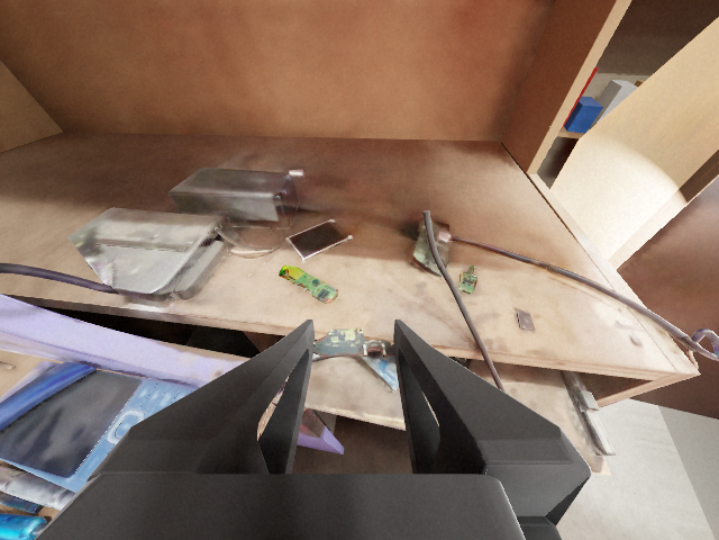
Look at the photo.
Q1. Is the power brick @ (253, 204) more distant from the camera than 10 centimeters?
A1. Yes

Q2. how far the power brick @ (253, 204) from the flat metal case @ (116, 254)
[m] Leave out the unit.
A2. 0.126

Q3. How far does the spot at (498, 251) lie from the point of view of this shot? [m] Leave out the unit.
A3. 0.225

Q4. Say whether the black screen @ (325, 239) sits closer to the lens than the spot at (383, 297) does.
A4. No

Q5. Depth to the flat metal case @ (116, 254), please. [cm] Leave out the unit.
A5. 20.5

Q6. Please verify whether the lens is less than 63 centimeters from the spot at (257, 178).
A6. Yes

